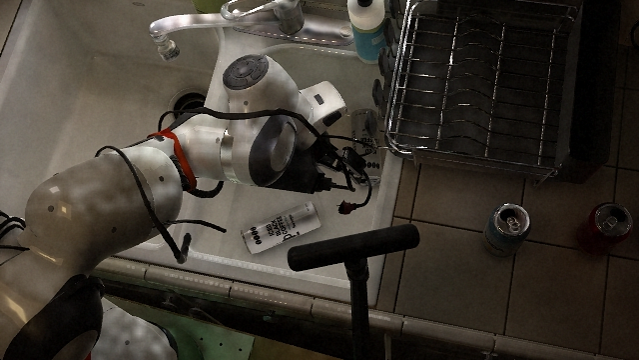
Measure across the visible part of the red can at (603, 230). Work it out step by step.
Actual size ≈ 6.3 cm
Opposite edges: (588, 215), (617, 244)
Size in pixels = sqrt((617 - 588)^2 + (244 - 215)^2) = 41 px
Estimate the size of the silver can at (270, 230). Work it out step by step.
Actual size ≈ 15.5 cm
Opposite edges: (244, 242), (317, 212)
Size in pixels = sqrt((317 - 244)^2 + (242 - 212)^2) = 79 px
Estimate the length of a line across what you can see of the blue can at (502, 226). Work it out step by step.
Actual size ≈ 6.3 cm
Opposite edges: (489, 218), (523, 241)
Size in pixels = sqrt((523 - 489)^2 + (241 - 218)^2) = 41 px
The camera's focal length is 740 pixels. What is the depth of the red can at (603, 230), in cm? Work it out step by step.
Depth = focal length * actual size / size in pixels = 740 * 6.3 / 41 = 113.7 cm
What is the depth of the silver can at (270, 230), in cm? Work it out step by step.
Depth = focal length * actual size / size in pixels = 740 * 15.5 / 79 = 145.2 cm
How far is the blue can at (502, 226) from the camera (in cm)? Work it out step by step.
Depth = focal length * actual size / size in pixels = 740 * 6.3 / 41 = 113.7 cm
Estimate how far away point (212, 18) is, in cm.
130.1
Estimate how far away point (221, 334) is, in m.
1.434
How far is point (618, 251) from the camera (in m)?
1.241
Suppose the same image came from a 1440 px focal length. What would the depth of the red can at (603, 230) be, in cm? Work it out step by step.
Depth = focal length * actual size / size in pixels = 1440 * 6.3 / 41 = 221.3 cm
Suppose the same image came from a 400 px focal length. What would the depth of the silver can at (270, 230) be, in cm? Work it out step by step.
Depth = focal length * actual size / size in pixels = 400 * 15.5 / 79 = 78.5 cm
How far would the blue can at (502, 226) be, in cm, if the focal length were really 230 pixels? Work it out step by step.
Depth = focal length * actual size / size in pixels = 230 * 6.3 / 41 = 35.3 cm
